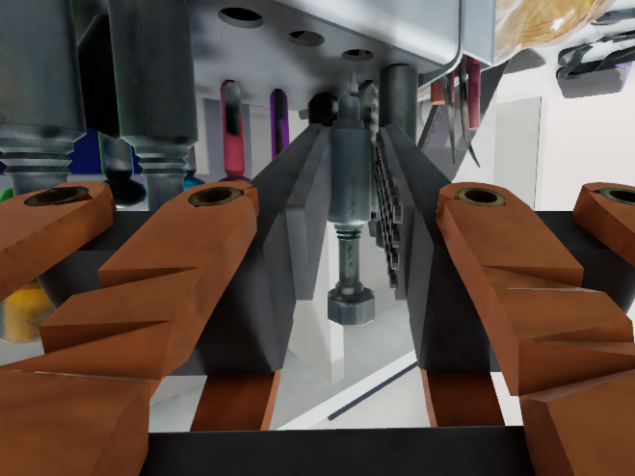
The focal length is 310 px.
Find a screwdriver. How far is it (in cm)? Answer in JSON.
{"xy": [277, 128], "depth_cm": 15.1}
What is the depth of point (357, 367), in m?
0.328
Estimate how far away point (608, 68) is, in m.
0.359
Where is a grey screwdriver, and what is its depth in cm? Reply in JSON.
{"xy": [351, 152], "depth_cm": 10.0}
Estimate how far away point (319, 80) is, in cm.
13.7
